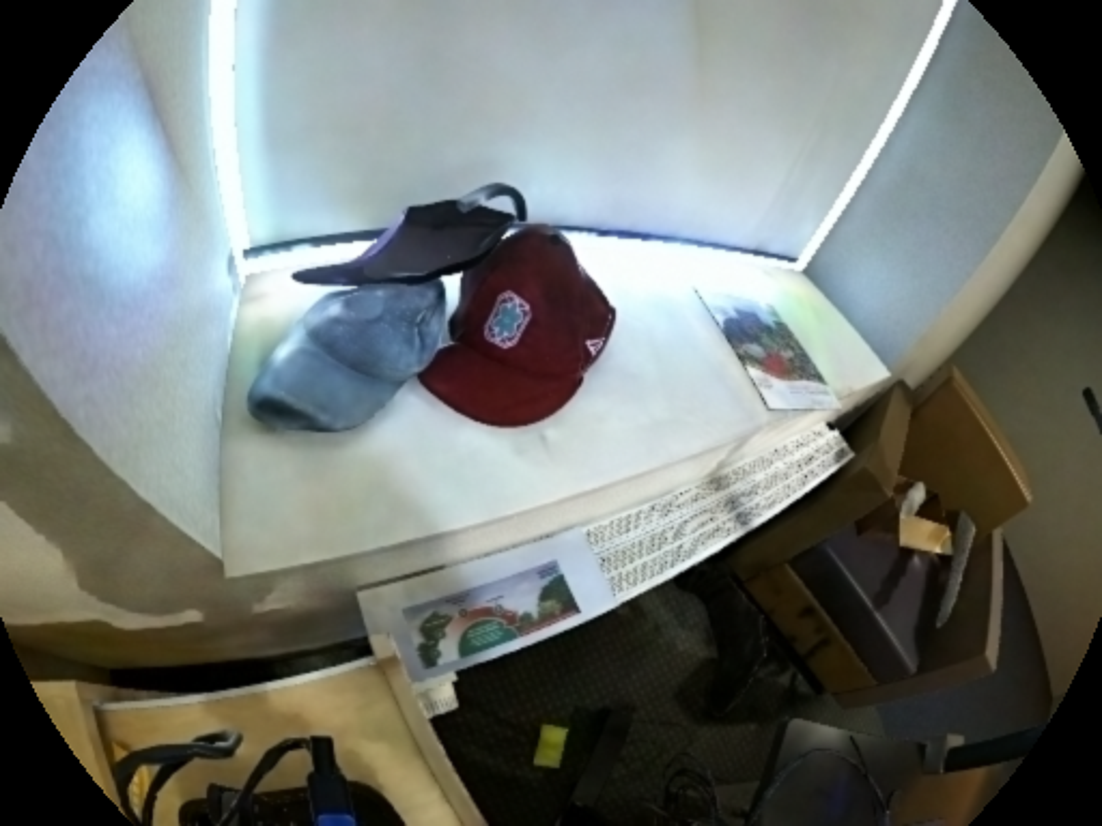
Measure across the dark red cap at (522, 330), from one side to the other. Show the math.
Physical size ~ 17.8 cm
Opposite edges: (458, 289), (586, 371)
Size in pixels = sqrt((586 - 458)**2 + (371 - 289)**2) = 152 px
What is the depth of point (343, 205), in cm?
42.7
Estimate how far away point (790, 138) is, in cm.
56.1
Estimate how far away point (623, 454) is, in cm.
40.9
